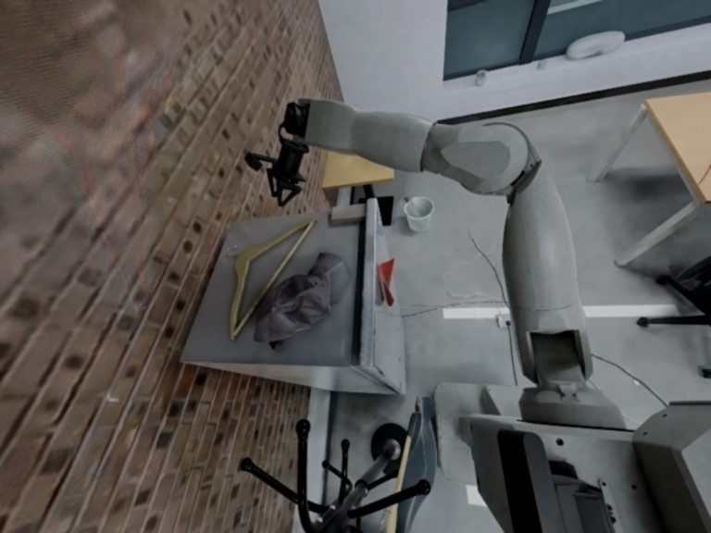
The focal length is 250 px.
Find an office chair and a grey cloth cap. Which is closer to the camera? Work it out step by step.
Office chair: at (705, 305), depth ≈ 132.3 cm
Grey cloth cap: at (296, 299), depth ≈ 57.1 cm
Depths: 57.1 < 132.3
Closer to the camera: grey cloth cap
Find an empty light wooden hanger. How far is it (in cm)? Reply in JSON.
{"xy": [242, 270], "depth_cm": 77.4}
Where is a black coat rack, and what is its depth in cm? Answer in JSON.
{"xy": [386, 442], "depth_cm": 167.5}
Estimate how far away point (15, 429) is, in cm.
45.0
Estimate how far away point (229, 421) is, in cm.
95.0
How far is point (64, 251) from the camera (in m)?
0.527
